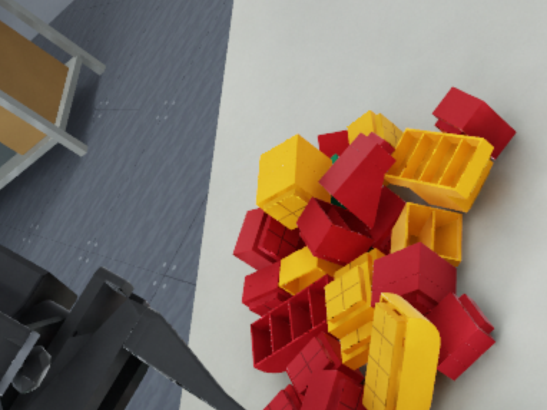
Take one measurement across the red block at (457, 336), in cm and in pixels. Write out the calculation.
Real size ≈ 3.5 cm
Edge pixels: (432, 310), (478, 359)
Size in the image = √((478 - 432)² + (359 - 310)²) = 67 px
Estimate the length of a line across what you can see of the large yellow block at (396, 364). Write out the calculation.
Real size ≈ 3.6 cm
Edge pixels: (368, 361), (436, 370)
Size in the image = √((436 - 368)² + (370 - 361)²) = 69 px
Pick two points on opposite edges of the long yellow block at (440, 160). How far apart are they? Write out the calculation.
Real size ≈ 4.2 cm
Edge pixels: (427, 201), (450, 133)
Size in the image = √((450 - 427)² + (201 - 133)²) = 72 px
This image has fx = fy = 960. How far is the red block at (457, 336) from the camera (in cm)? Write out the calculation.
Depth = focal length · real size / size in the image = 960 · 3.5 / 67 = 50.1 cm
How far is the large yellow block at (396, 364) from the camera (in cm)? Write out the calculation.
Depth = focal length · real size / size in the image = 960 · 3.6 / 69 = 50.1 cm
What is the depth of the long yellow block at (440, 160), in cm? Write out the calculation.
Depth = focal length · real size / size in the image = 960 · 4.2 / 72 = 56.0 cm
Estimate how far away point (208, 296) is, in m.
0.682
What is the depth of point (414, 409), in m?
0.471
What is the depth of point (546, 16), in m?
0.563
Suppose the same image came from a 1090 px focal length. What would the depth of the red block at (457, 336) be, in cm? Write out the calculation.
Depth = focal length · real size / size in the image = 1090 · 3.5 / 67 = 56.9 cm
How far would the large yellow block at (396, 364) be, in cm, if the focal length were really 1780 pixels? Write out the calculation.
Depth = focal length · real size / size in the image = 1780 · 3.6 / 69 = 92.9 cm
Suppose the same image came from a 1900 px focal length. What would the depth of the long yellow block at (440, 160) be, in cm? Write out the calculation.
Depth = focal length · real size / size in the image = 1900 · 4.2 / 72 = 110.8 cm
